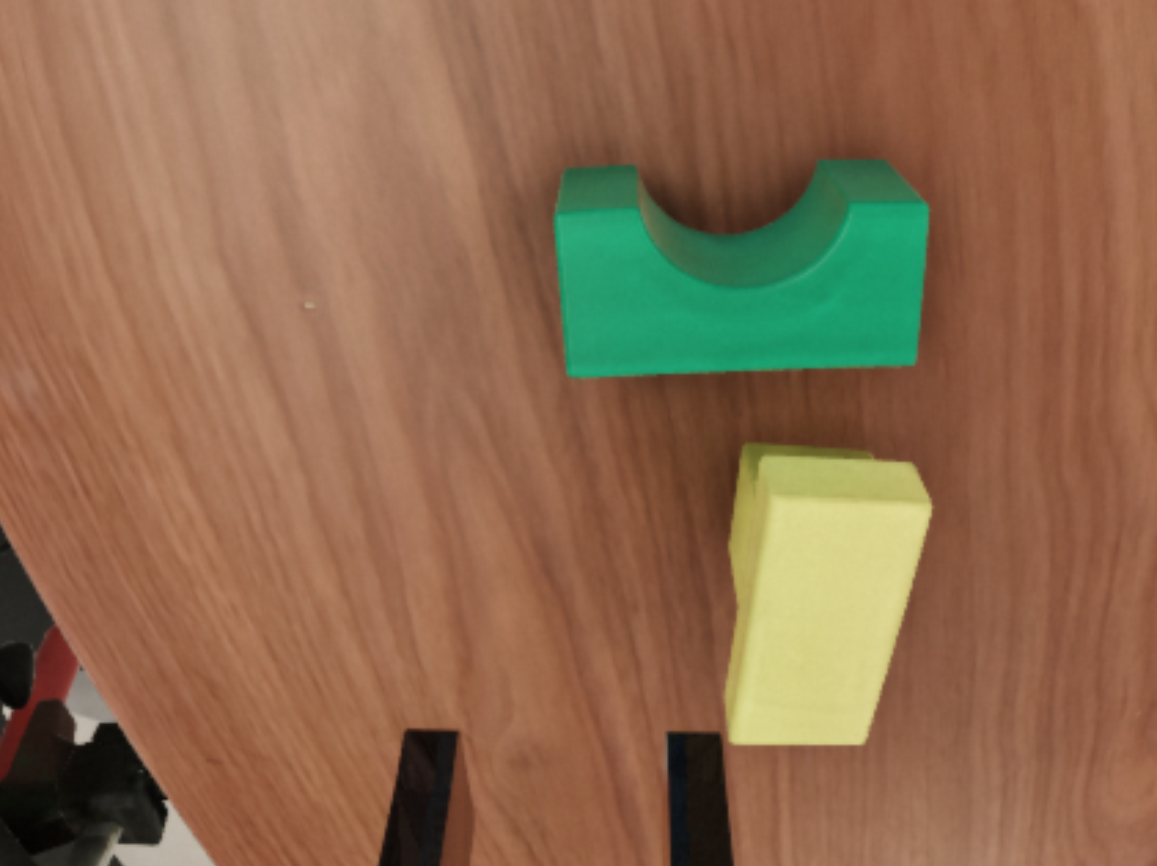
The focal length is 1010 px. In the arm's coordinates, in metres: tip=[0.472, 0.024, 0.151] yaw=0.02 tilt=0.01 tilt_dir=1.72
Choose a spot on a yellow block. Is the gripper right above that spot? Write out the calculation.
Yellow block: at (828, 688)
Where the gripper would land: (584, 430)
Error right in the image ≈ 0.047 m
Error up in the image ≈ -0.030 m
Image right, in the arm's axes = (cos(yaw), sin(yaw)) = (cos(0.02), sin(0.02)) = (1.000, 0.020)
Image up, in the arm's axes = (-sin(yaw), cos(yaw)) = (-0.020, 1.000)
Move = error right × image right + error up × image up = 0.047 × (1.000, 0.020) + (-0.030) × (-0.020, 1.000) = (0.048, -0.029) m
New position = tip + move = (0.472, 0.024) + (0.048, -0.029) = (0.520, -0.005) m
Distance to move = √(0.048² + (-0.029)²) = 0.056 m
Lined up (within 0.02 m)? 0.056 ≥ 0.02, so no
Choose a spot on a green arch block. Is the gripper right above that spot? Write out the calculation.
Green arch block: at (864, 213)
Where the gripper would land: (584, 430)
Error right in the image ≈ 0.046 m
Error up in the image ≈ 0.058 m
Image right, in the arm's axes = (cos(yaw), sin(yaw)) = (cos(0.02), sin(0.02)) = (1.000, 0.020)
Image up, in the arm's axes = (-sin(yaw), cos(yaw)) = (-0.020, 1.000)
Move = error right × image right + error up × image up = 0.046 × (1.000, 0.020) + 0.058 × (-0.020, 1.000) = (0.045, 0.059) m
New position = tip + move = (0.472, 0.024) + (0.045, 0.059) = (0.517, 0.083) m
Distance to move = √(0.045² + 0.059²) = 0.074 m
Lined up (within 0.02 m)? 0.074 ≥ 0.02, so no
